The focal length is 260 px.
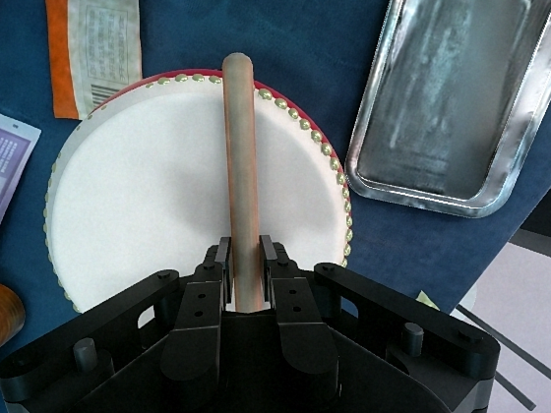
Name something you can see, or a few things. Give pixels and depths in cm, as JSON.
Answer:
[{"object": "drumstick", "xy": [241, 216], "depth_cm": 13.8}]

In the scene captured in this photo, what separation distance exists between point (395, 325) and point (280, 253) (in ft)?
0.21

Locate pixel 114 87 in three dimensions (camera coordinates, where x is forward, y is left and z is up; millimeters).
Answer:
(237, 157, 116)

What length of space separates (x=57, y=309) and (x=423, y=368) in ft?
1.24

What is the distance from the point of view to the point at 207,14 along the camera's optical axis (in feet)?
0.80

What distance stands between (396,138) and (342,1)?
0.14 metres

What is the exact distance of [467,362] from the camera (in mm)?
71

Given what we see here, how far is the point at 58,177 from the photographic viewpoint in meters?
0.15

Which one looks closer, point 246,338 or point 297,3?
point 246,338

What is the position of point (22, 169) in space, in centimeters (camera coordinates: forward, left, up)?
(24.3, 26.4, 3.8)

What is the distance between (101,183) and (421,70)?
308mm

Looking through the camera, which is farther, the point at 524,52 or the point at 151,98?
the point at 524,52

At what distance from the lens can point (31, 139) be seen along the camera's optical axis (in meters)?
0.24

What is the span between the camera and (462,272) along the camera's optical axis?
34.2 cm

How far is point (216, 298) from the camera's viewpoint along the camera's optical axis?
0.08 m

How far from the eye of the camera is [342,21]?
0.862ft

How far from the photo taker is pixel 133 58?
23.7 centimetres

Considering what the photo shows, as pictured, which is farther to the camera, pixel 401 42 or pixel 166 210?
pixel 401 42
